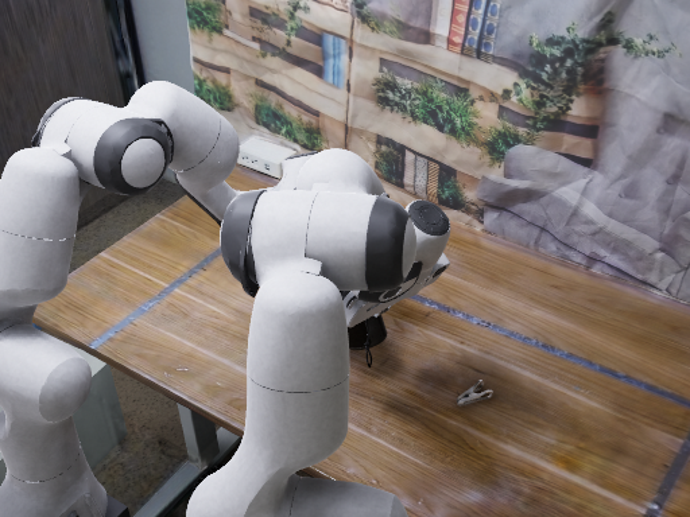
Question: The point at (444, 387) is how far from the camera? Give it in centimetres. Return JSON.
Answer: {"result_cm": 172}

Question: The point at (76, 138) is how far from the camera? Give it in centimetres. Return JSON.
Answer: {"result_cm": 125}

Question: The gray clothespin at (462, 399) is how far from the camera? Give it in centimetres. Return JSON.
Answer: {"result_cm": 167}

